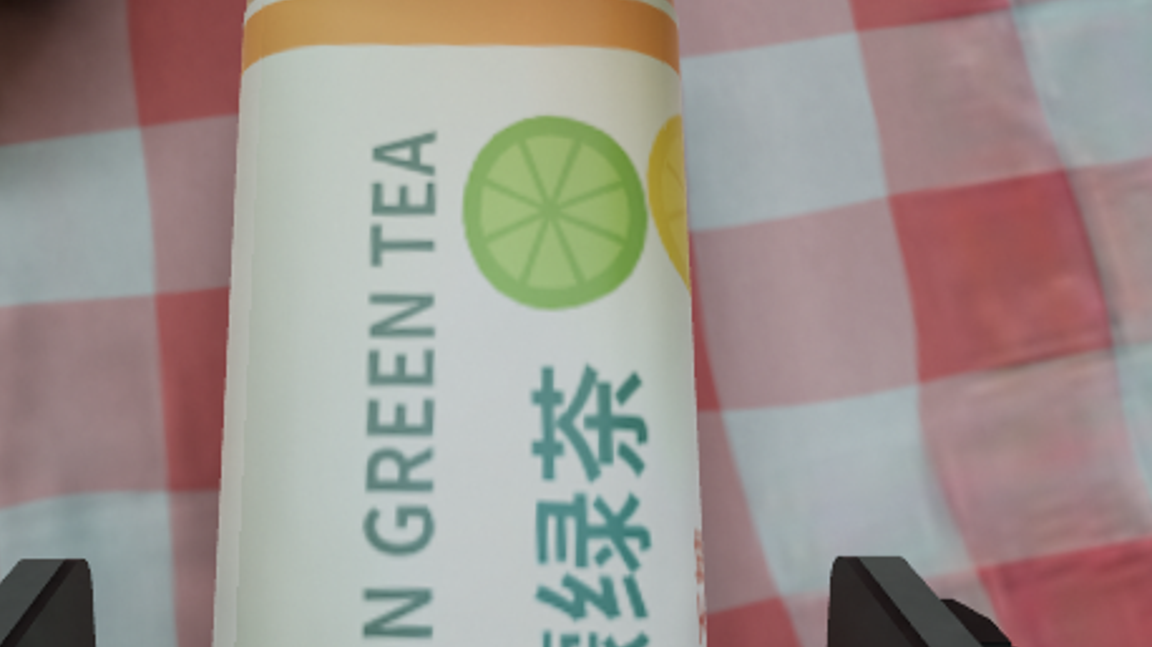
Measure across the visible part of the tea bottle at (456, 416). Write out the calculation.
Physical span ≈ 5.6 cm
Edges: (224, 419), (696, 413)
Span in the image = √((696 − 224)² + (419 − 413)²) = 472 px
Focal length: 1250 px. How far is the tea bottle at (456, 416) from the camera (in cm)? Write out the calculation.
Depth = focal length × physical span / span in the image = 1250 × 5.6 / 472 = 14.8 cm
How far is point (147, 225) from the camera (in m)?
0.21
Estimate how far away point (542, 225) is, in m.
0.15
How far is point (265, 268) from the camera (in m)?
0.15
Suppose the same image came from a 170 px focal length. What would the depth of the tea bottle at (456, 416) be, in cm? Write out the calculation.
Depth = focal length × physical span / span in the image = 170 × 5.6 / 472 = 2.0 cm
